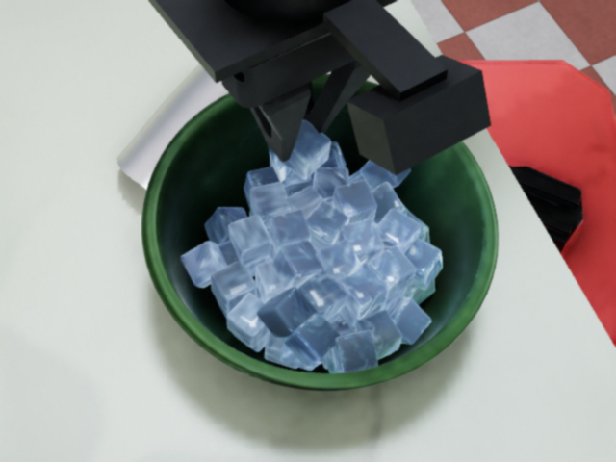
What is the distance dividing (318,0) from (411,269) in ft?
0.55

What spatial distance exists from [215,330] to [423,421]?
0.12m

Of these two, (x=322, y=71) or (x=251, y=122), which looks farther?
(x=251, y=122)

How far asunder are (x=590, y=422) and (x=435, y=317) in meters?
0.10

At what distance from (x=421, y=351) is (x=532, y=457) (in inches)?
3.87

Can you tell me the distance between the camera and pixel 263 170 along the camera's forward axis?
556 millimetres

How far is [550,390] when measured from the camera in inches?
20.99

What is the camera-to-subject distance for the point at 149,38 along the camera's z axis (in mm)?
625

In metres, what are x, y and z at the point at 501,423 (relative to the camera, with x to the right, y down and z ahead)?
(0.100, 0.099, 0.523)

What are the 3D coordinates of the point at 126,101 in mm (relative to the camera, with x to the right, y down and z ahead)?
(-107, -77, 602)

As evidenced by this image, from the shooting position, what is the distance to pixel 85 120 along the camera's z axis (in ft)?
1.95

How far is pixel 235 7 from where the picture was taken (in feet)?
1.29

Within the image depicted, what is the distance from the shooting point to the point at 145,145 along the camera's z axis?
55.7 centimetres

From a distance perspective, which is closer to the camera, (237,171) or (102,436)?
(102,436)

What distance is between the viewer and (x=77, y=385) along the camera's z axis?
0.52 metres

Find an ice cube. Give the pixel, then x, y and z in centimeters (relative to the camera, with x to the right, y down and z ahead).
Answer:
(320, 293), at (0.6, 3.0, 49.5)

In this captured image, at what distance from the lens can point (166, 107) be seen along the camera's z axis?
0.57 m

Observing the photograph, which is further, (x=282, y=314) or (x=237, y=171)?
(x=237, y=171)
